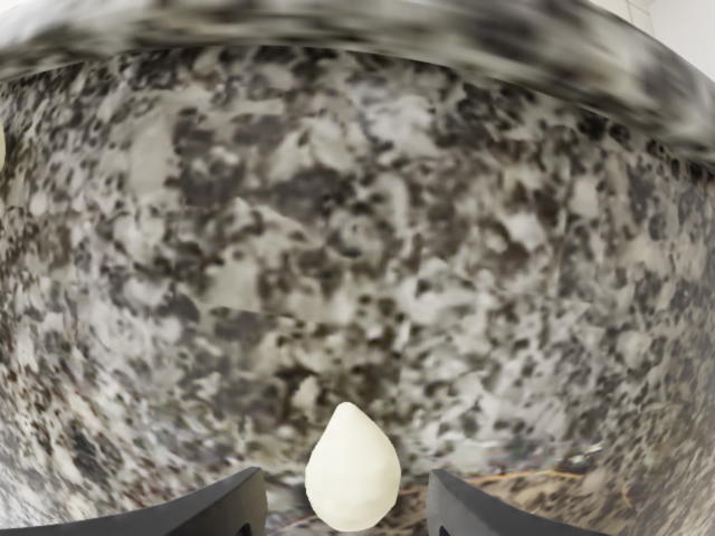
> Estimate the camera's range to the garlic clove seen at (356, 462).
0.067 metres
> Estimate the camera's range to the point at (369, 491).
0.065 metres
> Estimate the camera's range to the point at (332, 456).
0.069 metres
